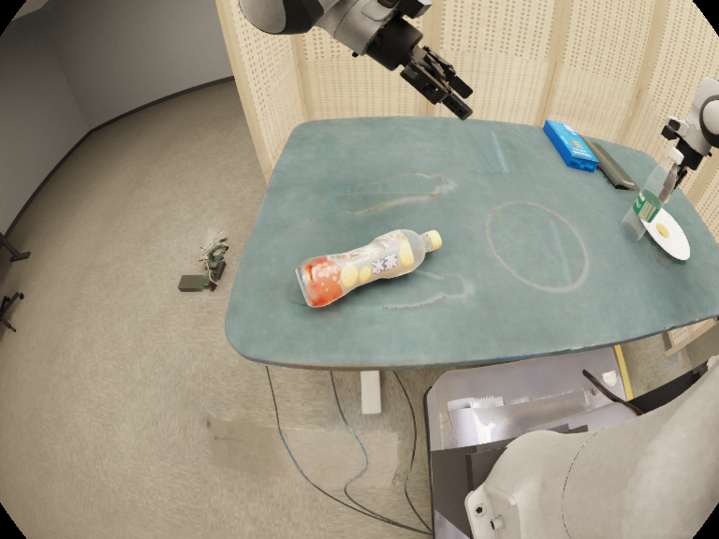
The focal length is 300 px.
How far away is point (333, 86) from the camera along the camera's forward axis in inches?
39.39

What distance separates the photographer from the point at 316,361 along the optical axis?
0.374 metres

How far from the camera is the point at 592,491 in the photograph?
0.352ft

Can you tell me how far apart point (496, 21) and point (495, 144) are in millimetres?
555

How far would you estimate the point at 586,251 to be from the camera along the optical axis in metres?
0.453

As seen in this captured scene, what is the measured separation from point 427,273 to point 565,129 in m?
0.715

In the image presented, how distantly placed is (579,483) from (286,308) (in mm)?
407

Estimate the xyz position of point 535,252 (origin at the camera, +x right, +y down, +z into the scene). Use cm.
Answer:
(31.1, -3.1, 45.9)

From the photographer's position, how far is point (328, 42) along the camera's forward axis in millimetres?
850

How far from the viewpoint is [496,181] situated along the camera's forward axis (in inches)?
22.73

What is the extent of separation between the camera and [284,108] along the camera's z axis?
0.858 meters

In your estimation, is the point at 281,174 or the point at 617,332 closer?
the point at 617,332

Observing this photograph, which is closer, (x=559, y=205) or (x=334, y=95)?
(x=559, y=205)

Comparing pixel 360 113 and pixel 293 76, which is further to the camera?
pixel 360 113

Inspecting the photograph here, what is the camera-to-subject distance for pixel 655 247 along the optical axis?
447mm

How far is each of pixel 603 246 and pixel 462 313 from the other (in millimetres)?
372

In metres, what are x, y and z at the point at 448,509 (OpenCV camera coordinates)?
(0.154, 0.413, 0.373)

